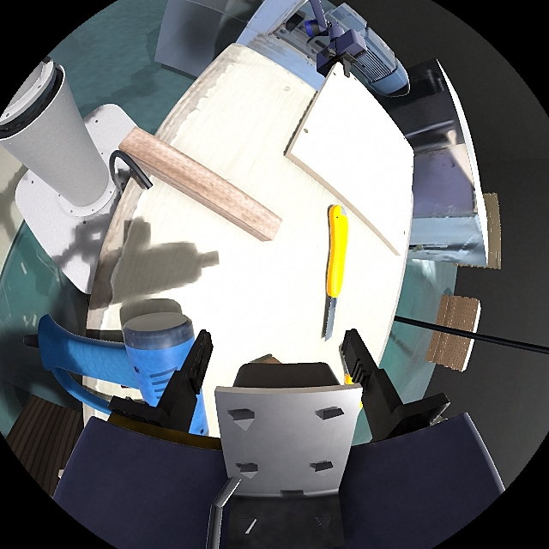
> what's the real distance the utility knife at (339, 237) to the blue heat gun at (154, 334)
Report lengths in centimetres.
Roughly 28.7 cm.
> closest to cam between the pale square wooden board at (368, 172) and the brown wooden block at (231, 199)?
The brown wooden block.
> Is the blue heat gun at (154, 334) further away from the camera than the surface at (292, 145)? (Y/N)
N.
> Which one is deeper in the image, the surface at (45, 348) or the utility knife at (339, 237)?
The utility knife at (339, 237).
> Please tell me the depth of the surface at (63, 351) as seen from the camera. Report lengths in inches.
Roughly 5.5 in.
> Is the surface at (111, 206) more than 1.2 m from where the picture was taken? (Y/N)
N.
